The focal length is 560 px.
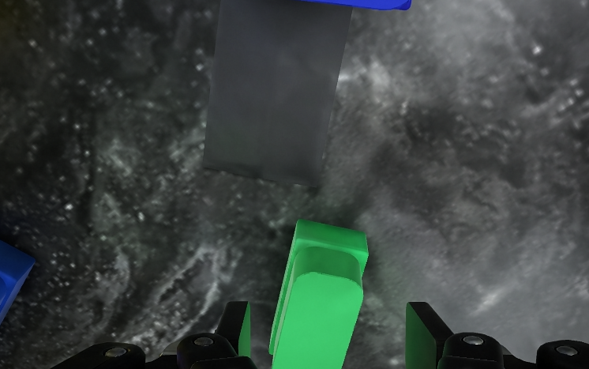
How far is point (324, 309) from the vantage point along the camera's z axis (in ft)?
0.725

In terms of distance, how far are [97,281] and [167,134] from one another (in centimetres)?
8.5

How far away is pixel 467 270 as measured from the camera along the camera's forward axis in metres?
0.255

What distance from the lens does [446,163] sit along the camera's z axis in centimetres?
23.4

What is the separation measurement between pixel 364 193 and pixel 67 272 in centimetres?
14.6

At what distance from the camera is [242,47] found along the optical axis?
0.219 metres

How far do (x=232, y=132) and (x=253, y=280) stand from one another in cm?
7.4

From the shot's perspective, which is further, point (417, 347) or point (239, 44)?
point (239, 44)

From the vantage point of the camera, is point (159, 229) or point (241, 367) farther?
point (159, 229)

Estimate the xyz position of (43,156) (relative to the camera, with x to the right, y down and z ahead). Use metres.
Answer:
(-0.109, -0.012, 0.242)

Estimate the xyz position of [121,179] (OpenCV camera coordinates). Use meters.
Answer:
(-0.076, -0.002, 0.245)

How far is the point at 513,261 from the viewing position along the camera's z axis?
252 mm

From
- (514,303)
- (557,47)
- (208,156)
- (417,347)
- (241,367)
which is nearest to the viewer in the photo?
(241,367)

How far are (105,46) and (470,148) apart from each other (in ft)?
0.504

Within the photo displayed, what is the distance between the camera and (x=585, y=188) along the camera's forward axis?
0.772 ft

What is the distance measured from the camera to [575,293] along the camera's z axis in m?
0.257

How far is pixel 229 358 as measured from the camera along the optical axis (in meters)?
0.105
